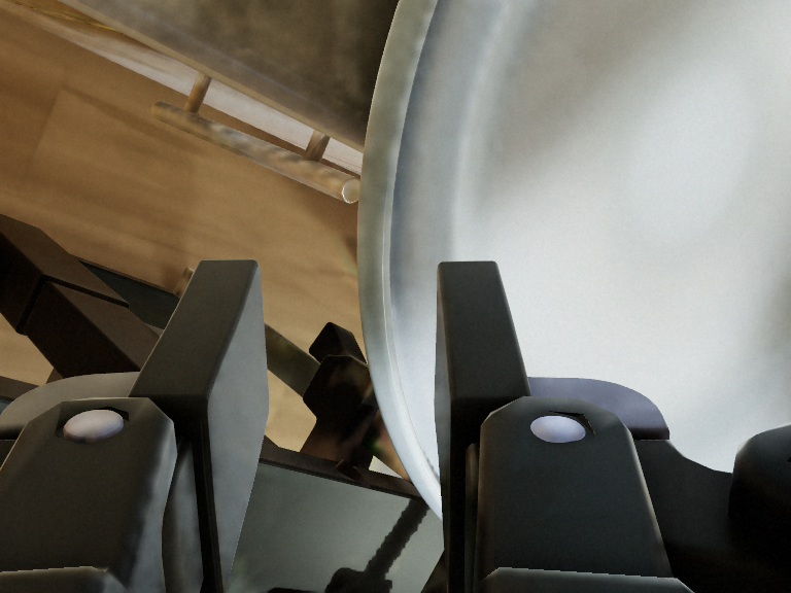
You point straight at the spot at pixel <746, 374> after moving 4 inches to the right and 3 inches down.
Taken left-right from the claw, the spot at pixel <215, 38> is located 1 inch to the left.
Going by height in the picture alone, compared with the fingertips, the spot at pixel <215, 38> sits higher.
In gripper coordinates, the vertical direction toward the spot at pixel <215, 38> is up.
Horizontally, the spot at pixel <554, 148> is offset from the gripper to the right.
